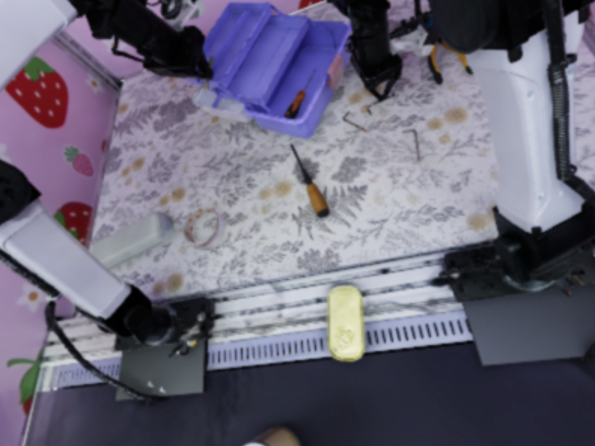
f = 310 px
The pale container seen at x=157, y=228 appears at a camera distance of 65.5 cm.
A straight line from the pale container seen at x=157, y=228 to the yellow sardine tin seen at x=338, y=302 would be 40.6 cm long.
The nearer to the camera, of point x=502, y=158 and the yellow sardine tin seen at x=338, y=302, is point x=502, y=158.
Relative to the camera, point x=344, y=392 sits at a depth of 47.8 cm.
Point x=234, y=145 has a depth from the camera of 71.4 cm.
